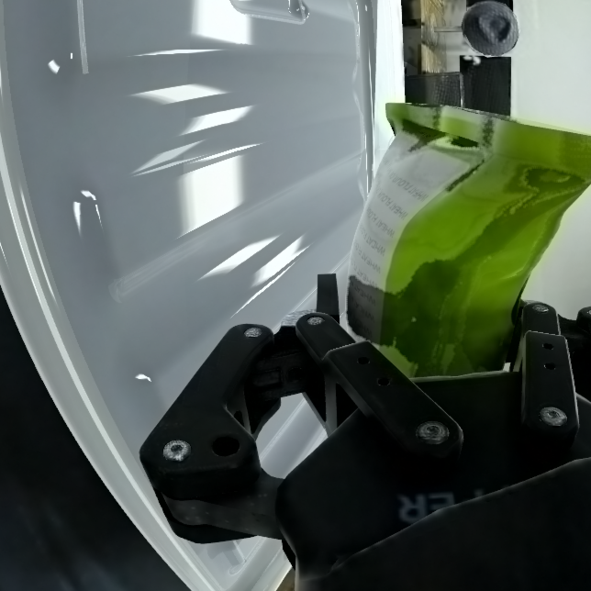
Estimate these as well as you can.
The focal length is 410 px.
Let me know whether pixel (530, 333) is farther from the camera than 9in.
Nope.

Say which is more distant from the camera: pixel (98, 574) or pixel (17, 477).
Pixel (98, 574).

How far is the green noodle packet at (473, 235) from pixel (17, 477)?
Approximately 5.2in.

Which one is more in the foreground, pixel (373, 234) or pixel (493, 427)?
Pixel (493, 427).

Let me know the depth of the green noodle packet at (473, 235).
Approximately 3.6in.

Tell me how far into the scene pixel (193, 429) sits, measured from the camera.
Approximately 3.2in.

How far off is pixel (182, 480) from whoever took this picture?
Approximately 2.8in.

